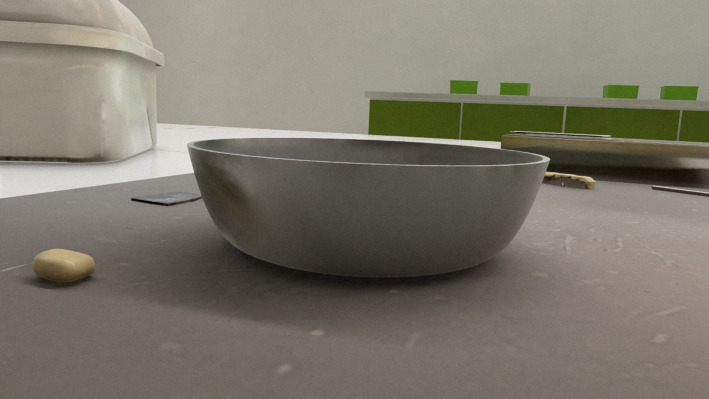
<question>the depth at the grey bowl @ <334, 198>? Round it.</question>
<answer>11 cm</answer>
<question>is the surface at <370, 358> nearer to camera compared to the surface at <51, 21>
Reply YES or NO.</question>
<answer>YES</answer>
<question>The surface at <345, 140> is how far from the camera? Round it.</question>
<answer>20 cm</answer>
<question>So how far away from us is the surface at <99, 119> in this picture? Round it.</question>
<answer>36 cm</answer>
<question>What distance is the surface at <517, 387> from the camera at? Round it.</question>
<answer>8 cm</answer>
